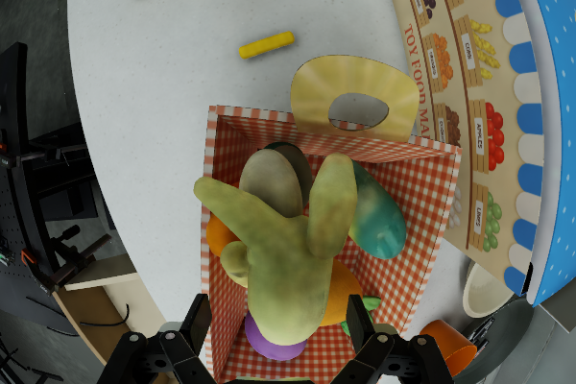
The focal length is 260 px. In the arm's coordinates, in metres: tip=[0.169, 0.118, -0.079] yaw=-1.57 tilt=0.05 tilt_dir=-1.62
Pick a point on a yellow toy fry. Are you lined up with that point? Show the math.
Yellow toy fry: pixel (247, 51)
Going straight down, the gripper lands at: (278, 283)
Error right in the picture: about -0.028 m
Error up in the picture: about 0.182 m
Picture right, in the arm's axes = (cos(yaw), sin(yaw)) = (cos(-1.57), sin(-1.57)) = (0.001, -1.000)
Picture up, in the arm's axes = (-sin(yaw), cos(yaw)) = (1.000, 0.001)
Move = error right * picture right + error up * picture up = -0.028 * (0.001, -1.000) + 0.182 * (1.000, 0.001) = (0.182, 0.028) m
Target = tip + move = (0.169, 0.118) + (0.182, 0.028) = (0.351, 0.146) m
Distance to move = sqrt(0.182^2 + 0.028^2) = 0.184 m
Lined up (within 0.02 m)? 0.184 >= 0.02, so no
